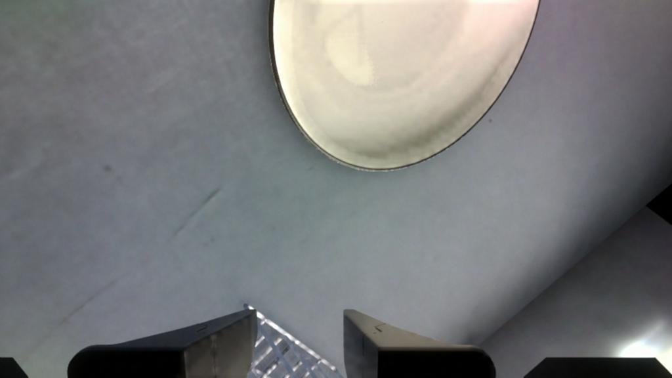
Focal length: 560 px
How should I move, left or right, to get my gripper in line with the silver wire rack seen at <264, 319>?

Looks like left.

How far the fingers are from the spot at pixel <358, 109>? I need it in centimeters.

I estimate 15.2 cm.

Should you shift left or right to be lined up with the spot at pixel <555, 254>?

The answer is right.

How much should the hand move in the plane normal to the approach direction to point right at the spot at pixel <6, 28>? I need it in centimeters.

Aligning the claw with the spot at pixel <6, 28> in the tool frame takes 11.7 cm to the left and 10.4 cm up.

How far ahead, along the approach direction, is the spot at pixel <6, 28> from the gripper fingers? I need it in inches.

1.7 in.

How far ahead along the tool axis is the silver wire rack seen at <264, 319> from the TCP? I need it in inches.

The silver wire rack seen at <264, 319>: 5.6 in.

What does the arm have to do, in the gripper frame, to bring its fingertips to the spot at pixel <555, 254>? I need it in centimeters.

It's 22.9 cm to the right, 10.7 cm down and 32.7 cm forward.

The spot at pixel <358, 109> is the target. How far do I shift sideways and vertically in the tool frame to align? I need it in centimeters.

In the gripper's own frame, pointing the fingers straight at the spot at pixel <358, 109> calls for a shift of 2.6 cm to the right and 6.0 cm up.

